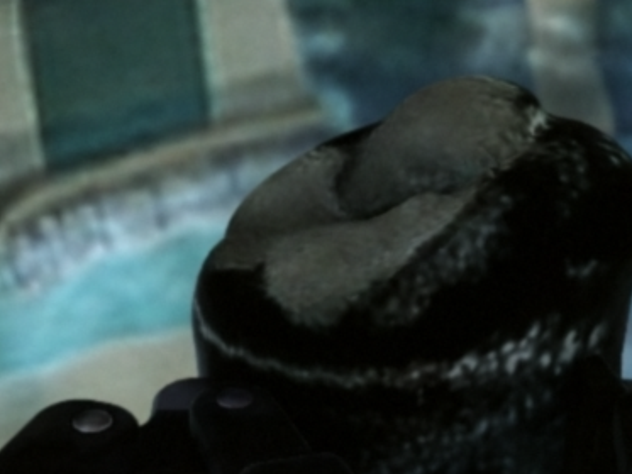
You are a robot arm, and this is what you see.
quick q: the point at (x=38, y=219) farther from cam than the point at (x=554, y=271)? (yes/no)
yes
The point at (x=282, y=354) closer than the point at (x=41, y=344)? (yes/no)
yes
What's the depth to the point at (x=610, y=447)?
5.1 in
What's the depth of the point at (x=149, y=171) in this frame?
8.1 in
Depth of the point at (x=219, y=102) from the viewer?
8.0 in
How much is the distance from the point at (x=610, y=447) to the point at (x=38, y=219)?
5.4 in
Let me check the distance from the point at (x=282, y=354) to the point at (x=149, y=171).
3.7 in
